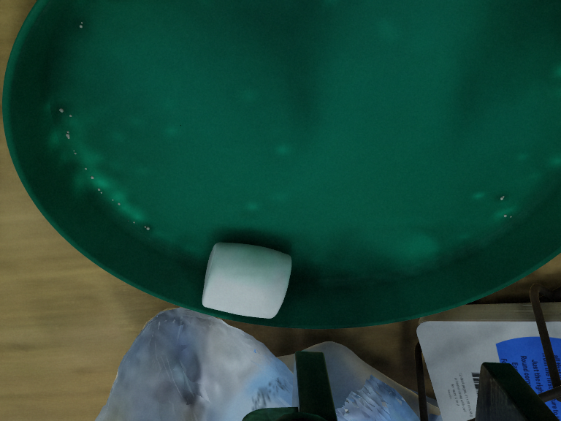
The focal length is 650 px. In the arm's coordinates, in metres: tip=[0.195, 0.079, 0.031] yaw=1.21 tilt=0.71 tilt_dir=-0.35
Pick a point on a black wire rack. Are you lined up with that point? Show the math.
Black wire rack: at (543, 291)
Where the gripper would land if lowered vertically: (379, 156)
Offset right in the picture: about 0.082 m
Offset up in the picture: about -0.077 m
Picture right, in the arm's axes = (cos(yaw), sin(yaw)) = (cos(1.21), sin(1.21)) = (0.353, 0.936)
Picture up, in the arm's axes = (-sin(yaw), cos(yaw)) = (-0.936, 0.353)
Move = offset right * picture right + offset up * picture up = 0.082 * (0.353, 0.936) + (-0.077) * (-0.936, 0.353) = (0.101, 0.050) m
New position = tip + move = (0.195, 0.079) + (0.101, 0.050) = (0.296, 0.129) m
Length of the move = sqrt(0.101^2 + 0.050^2) = 0.113 m
Lined up (within 0.02 m)? 0.113 >= 0.02, so no
